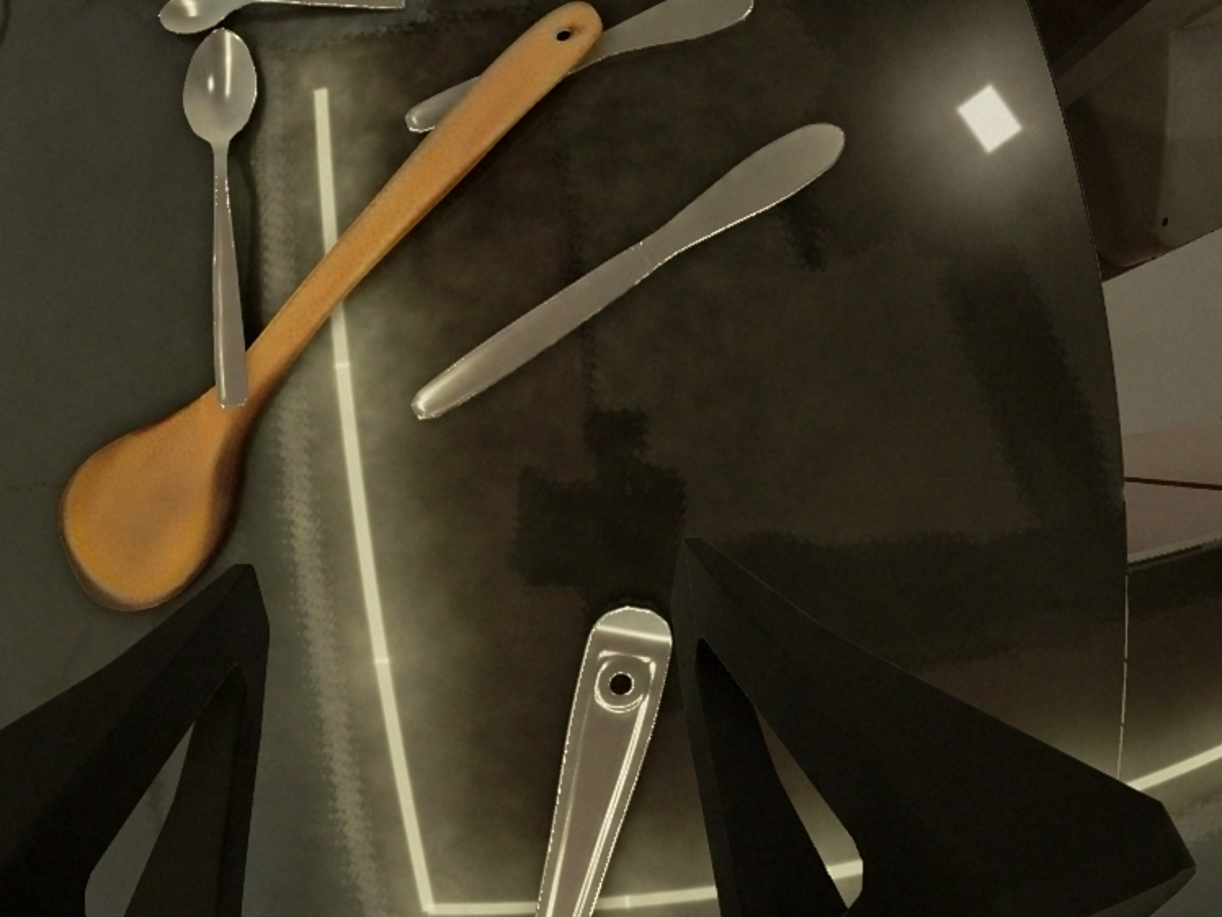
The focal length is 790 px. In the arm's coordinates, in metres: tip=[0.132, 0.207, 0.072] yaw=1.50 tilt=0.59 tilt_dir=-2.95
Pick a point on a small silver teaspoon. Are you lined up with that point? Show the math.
Small silver teaspoon: pixel (183, 18)
Going straight down, the gripper lands at: (554, 493)
Offset right in the picture ≈ -0.159 m
Offset up in the picture ≈ 0.205 m
Picture right, in the arm's axes = (cos(yaw), sin(yaw)) = (cos(1.50), sin(1.50)) = (0.071, 0.997)
Picture up, in the arm's axes = (-sin(yaw), cos(yaw)) = (-0.997, 0.071)
Move = offset right × picture right + offset up × picture up = -0.159 × (0.071, 0.997) + 0.205 × (-0.997, 0.071) = (-0.216, -0.144) m
New position = tip + move = (0.132, 0.207) + (-0.216, -0.144) = (-0.084, 0.063) m
Distance to move = √((-0.216)² + (-0.144)²) = 0.260 m
Lined up (within 0.02 m)? 0.260 ≥ 0.02, so no
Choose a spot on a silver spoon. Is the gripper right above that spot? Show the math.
Silver spoon: pixel (208, 89)
Going straight down, the gripper lands at: (554, 493)
Offset right in the picture ≈ -0.140 m
Offset up in the picture ≈ 0.166 m
Picture right, in the arm's axes = (cos(yaw), sin(yaw)) = (cos(1.50), sin(1.50)) = (0.071, 0.997)
Picture up, in the arm's axes = (-sin(yaw), cos(yaw)) = (-0.997, 0.071)
Move = offset right × picture right + offset up × picture up = -0.140 × (0.071, 0.997) + 0.166 × (-0.997, 0.071) = (-0.175, -0.128) m
New position = tip + move = (0.132, 0.207) + (-0.175, -0.128) = (-0.043, 0.079) m
Distance to move = √((-0.175)² + (-0.128)²) = 0.217 m
Lined up (within 0.02 m)? 0.217 ≥ 0.02, so no
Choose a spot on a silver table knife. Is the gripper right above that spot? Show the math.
Silver table knife: pixel (798, 149)
Going straight down, the gripper lands at: (554, 493)
Offset right in the picture ≈ 0.092 m
Offset up in the picture ≈ 0.124 m
Picture right, in the arm's axes = (cos(yaw), sin(yaw)) = (cos(1.50), sin(1.50)) = (0.071, 0.997)
Picture up, in the arm's axes = (-sin(yaw), cos(yaw)) = (-0.997, 0.071)
Move = offset right × picture right + offset up × picture up = 0.092 × (0.071, 0.997) + 0.124 × (-0.997, 0.071) = (-0.117, 0.101) m
New position = tip + move = (0.132, 0.207) + (-0.117, 0.101) = (0.015, 0.308) m
Distance to move = √((-0.117)² + 0.101²) = 0.155 m
Lined up (within 0.02 m)? 0.155 ≥ 0.02, so no
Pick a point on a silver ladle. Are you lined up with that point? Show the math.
Silver ladle: pixel (606, 793)
Going straight down, the gripper lands at: (554, 493)
Offset right in the picture ≈ 0.019 m
Offset up in the picture ≈ -0.112 m
Picture right, in the arm's axes = (cos(yaw), sin(yaw)) = (cos(1.50), sin(1.50)) = (0.071, 0.997)
Picture up, in the arm's axes = (-sin(yaw), cos(yaw)) = (-0.997, 0.071)
Move = offset right × picture right + offset up × picture up = 0.019 × (0.071, 0.997) + (-0.112) × (-0.997, 0.071) = (0.113, 0.011) m
New position = tip + move = (0.132, 0.207) + (0.113, 0.011) = (0.245, 0.218) m
Distance to move = √(0.113² + 0.011²) = 0.114 m
Lined up (within 0.02 m)? 0.114 ≥ 0.02, so no
